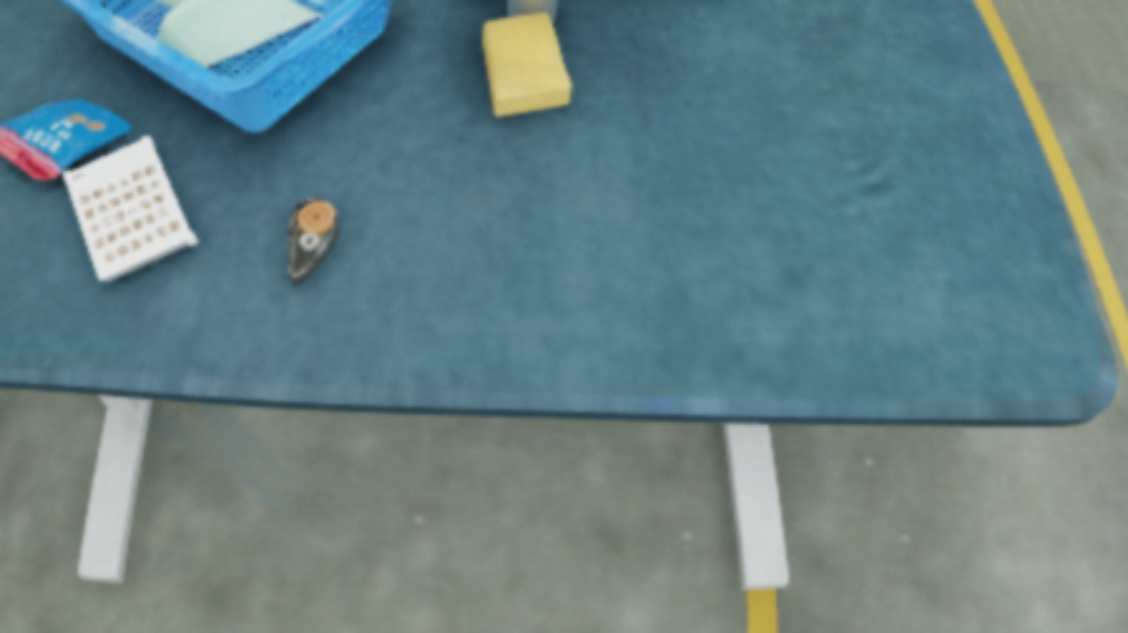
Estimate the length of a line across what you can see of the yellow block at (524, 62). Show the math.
True size ≈ 7.6 cm
Opposite edges: (487, 69), (562, 57)
Size in pixels = √((562 - 487)² + (69 - 57)²) = 76 px
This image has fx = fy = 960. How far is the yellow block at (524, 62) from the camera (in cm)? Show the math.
Depth = focal length × true size / size in pixels = 960 × 7.6 / 76 = 96.0 cm
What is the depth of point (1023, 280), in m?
0.842
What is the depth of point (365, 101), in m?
0.927
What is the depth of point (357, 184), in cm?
86.9
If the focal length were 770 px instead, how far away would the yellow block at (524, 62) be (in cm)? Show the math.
Depth = focal length × true size / size in pixels = 770 × 7.6 / 76 = 77.0 cm
